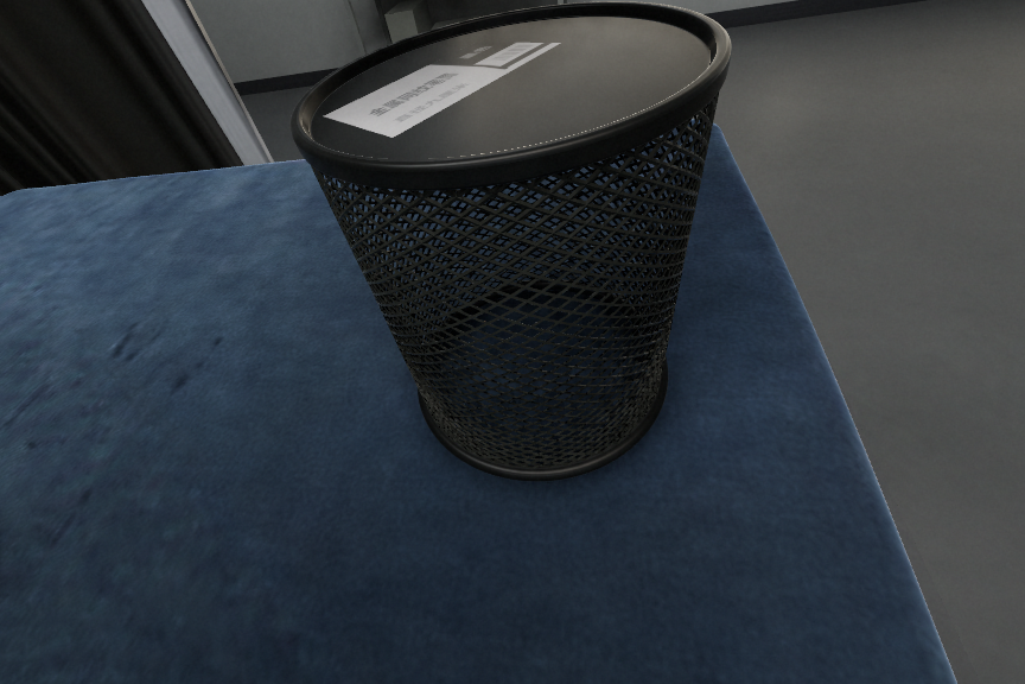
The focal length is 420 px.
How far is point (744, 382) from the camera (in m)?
0.136
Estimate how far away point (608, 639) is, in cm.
9.8
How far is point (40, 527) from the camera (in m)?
0.142
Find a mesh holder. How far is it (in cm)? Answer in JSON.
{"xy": [649, 65], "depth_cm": 7.4}
